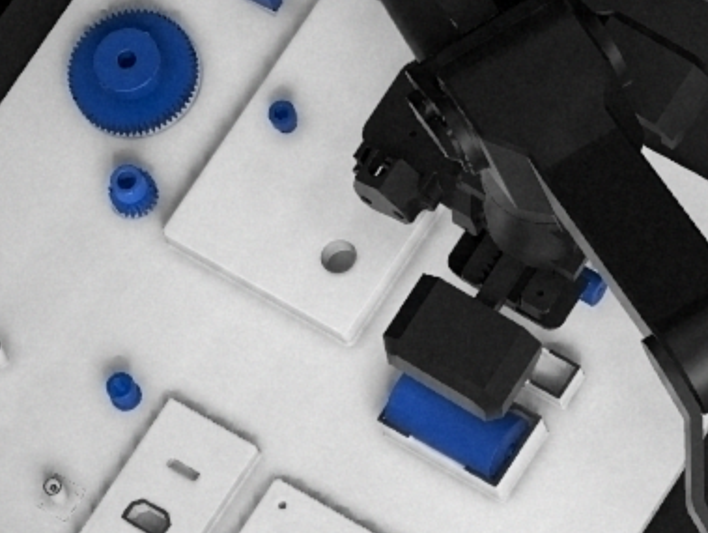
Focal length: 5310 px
Q: the depth at the small blue gear at x=127, y=193? Reply in plain English.
A: About 2.49 m from the camera.
Q: Compute the depth of the spot at pixel x=124, y=294 in camera coordinates. Reply in plain English.
A: Somewhere near 2.49 m.
Q: How far would I have to move to get from the small blue gear at x=127, y=193 to the spot at pixel x=466, y=260 in a straight line? Reply in plain English.
A: I'd say 0.21 m.
Q: What's the z-distance of the spot at pixel x=226, y=489 from the camera? Reply in plain English.
A: Roughly 2.44 m from the viewpoint.
Q: Depth to the large blue gear at x=129, y=88, please. Reply in plain English.
A: About 2.51 m from the camera.
Q: Tell me how far into the scene the spot at pixel x=654, y=474 sits, measured from the camera. Reply in plain English.
A: It's about 2.41 m away.
Q: I'd like the distance from the camera to the spot at pixel x=466, y=260. Reply in plain English.
A: 2.35 m, roughly.
